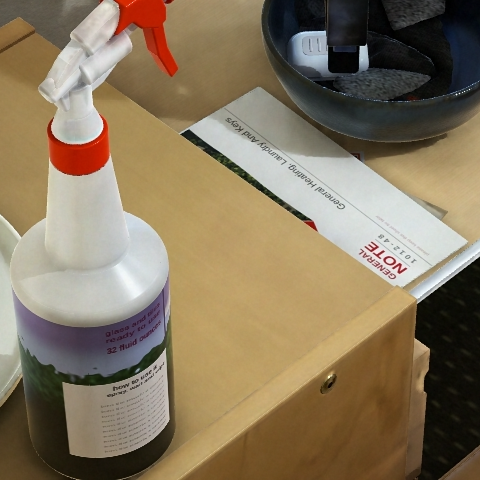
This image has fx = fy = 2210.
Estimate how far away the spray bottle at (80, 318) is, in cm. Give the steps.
Physical size ≈ 8.7 cm
Opposite edges: (16, 321), (170, 314)
Apparent size = √((170 − 16)² + (321 − 314)²) = 154 px
Depth = focal length × physical size ÷ apparent size = 2210 × 8.7 ÷ 154 = 124.9 cm
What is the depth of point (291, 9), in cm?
161.1
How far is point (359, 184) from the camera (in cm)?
153.3
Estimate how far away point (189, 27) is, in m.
1.656
